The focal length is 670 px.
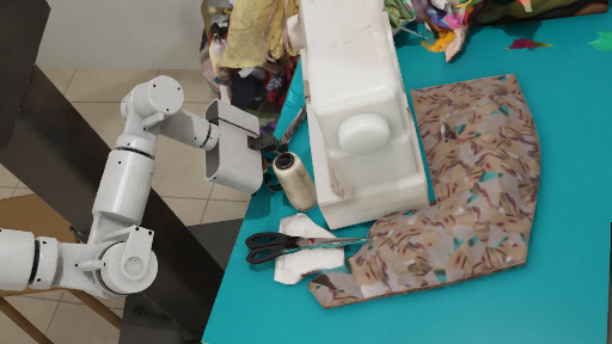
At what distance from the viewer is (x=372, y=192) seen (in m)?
1.074

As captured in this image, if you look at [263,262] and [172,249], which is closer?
[263,262]

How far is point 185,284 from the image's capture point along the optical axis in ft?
5.174

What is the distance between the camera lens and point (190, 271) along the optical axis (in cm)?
159.2

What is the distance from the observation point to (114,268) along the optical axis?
2.719 ft

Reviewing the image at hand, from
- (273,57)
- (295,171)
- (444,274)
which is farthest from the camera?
(273,57)

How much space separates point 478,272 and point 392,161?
219 mm

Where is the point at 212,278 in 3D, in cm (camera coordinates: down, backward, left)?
(27.4, -171.4, 24.0)

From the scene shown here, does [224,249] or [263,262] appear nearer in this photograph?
[263,262]

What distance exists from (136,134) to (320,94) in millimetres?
293

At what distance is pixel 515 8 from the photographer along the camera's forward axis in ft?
4.214

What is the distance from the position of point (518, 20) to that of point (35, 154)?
0.935 meters

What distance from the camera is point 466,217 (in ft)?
3.409

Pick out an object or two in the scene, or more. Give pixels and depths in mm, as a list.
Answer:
- white sewing machine (362,115): 921 mm
- brown printed cloth (490,182): 1058 mm
- scissors (281,241): 1158 mm
- white cloth (312,257): 1135 mm
- orange cloth (439,37): 1343 mm
- cream thread spool (286,173): 1116 mm

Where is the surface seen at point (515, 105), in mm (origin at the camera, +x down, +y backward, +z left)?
(-115, -1159, -363)

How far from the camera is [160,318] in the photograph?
1904 millimetres

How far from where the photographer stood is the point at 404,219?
1101mm

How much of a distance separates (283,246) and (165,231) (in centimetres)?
44.2
